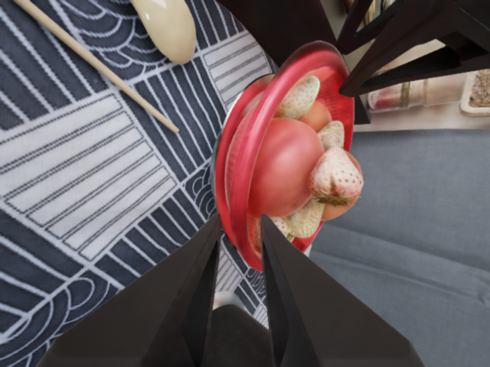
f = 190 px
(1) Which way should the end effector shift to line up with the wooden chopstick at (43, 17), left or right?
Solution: left
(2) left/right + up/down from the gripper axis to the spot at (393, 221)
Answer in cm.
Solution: right: 23.8 cm and down: 13.2 cm
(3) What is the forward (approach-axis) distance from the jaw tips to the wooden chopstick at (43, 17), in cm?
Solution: roughly 3.5 cm
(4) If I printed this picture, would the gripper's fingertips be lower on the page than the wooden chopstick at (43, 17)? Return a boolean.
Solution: true
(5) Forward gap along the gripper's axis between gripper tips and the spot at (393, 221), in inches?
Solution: roughly 5.6 in
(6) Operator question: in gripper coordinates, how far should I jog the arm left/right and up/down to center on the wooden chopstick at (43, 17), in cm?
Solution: left: 9.2 cm and up: 9.6 cm
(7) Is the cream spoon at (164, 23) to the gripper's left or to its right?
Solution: left
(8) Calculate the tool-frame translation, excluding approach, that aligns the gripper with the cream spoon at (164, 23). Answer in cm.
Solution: left: 4.7 cm and up: 9.9 cm
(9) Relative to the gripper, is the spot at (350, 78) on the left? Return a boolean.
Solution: false
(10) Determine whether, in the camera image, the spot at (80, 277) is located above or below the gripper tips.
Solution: below
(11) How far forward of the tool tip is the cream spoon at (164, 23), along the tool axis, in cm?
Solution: roughly 6.9 cm
